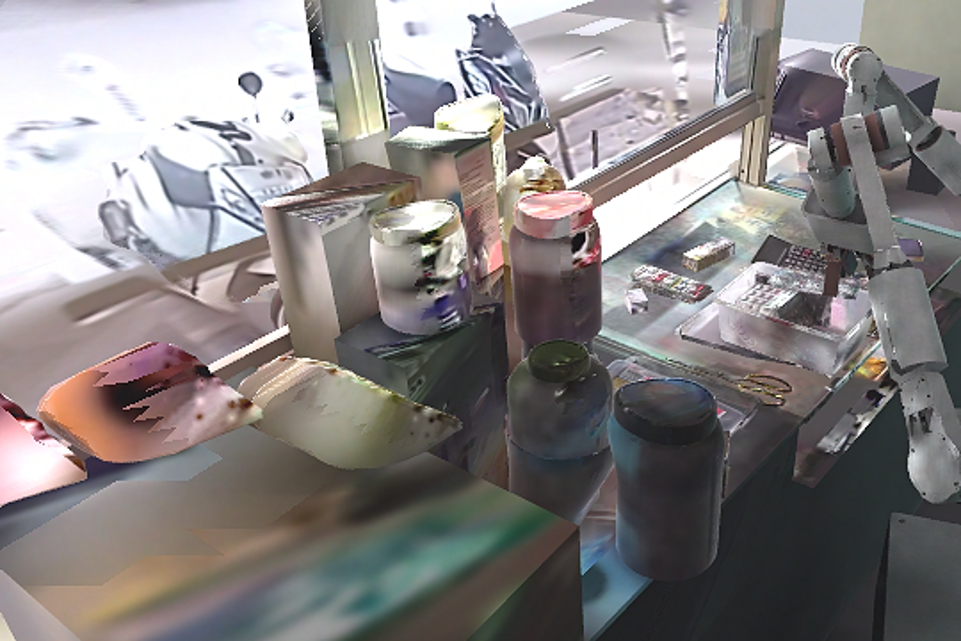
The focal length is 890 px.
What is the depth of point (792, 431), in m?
1.288
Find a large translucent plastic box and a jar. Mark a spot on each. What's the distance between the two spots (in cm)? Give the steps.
Large translucent plastic box: pixel (776, 339), depth ≈ 139.8 cm
Jar: pixel (419, 285), depth ≈ 97.7 cm
Gap in the image plane ≈ 49.5 cm
Depth gap = 139.8 − 97.7 = 42.1 cm
Distance = √(gap in the image plane² + depth gap²) = √(49.5² + 42.1²) = 65.0 cm
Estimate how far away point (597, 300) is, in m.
1.117
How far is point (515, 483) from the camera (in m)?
1.074
